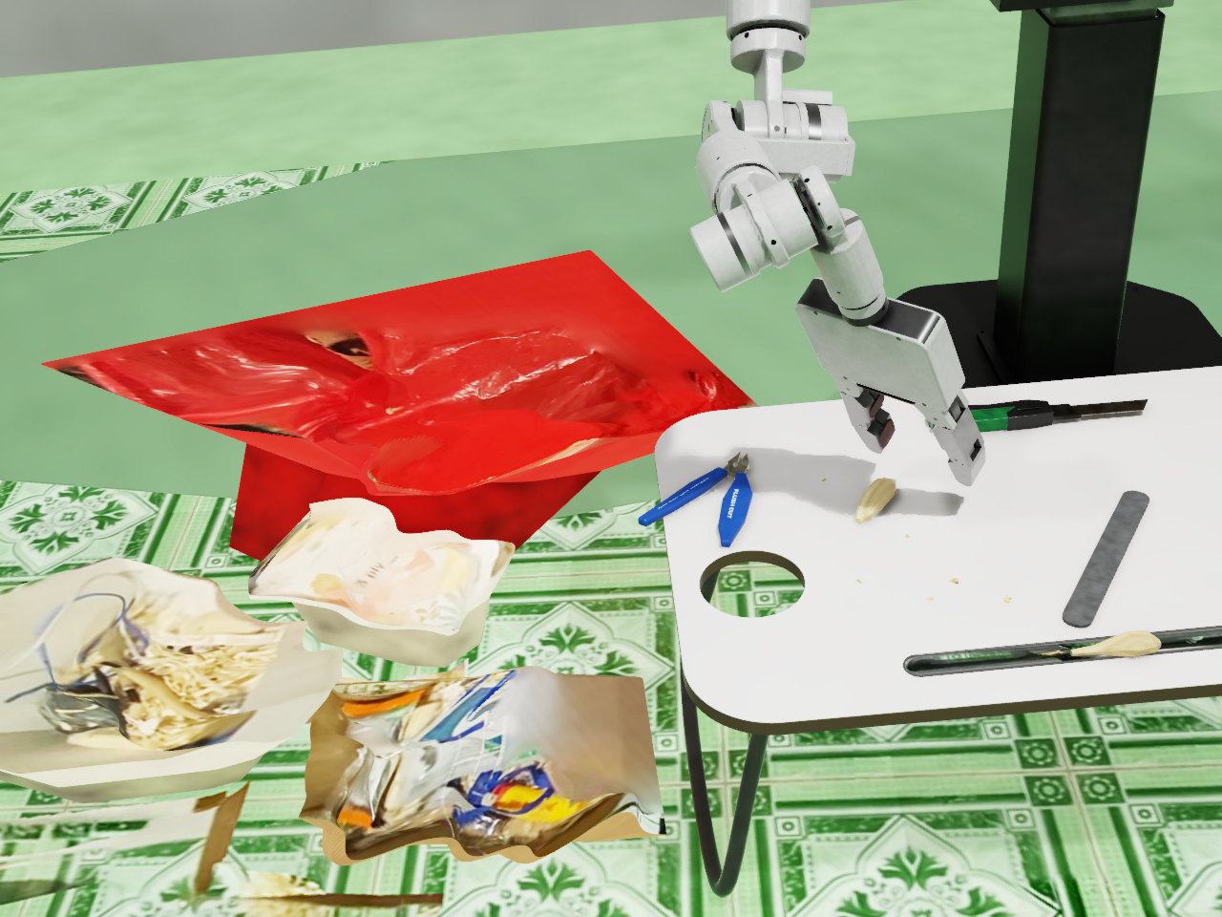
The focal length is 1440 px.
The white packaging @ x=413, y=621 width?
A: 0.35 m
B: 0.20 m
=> B: 0.20 m
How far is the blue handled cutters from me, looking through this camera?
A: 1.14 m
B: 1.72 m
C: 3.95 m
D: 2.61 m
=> B: 1.72 m
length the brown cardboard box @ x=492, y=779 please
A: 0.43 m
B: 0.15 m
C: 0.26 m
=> A: 0.43 m
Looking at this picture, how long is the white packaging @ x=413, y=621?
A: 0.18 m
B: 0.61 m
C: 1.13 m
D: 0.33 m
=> D: 0.33 m
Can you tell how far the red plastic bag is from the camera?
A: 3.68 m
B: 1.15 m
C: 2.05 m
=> C: 2.05 m
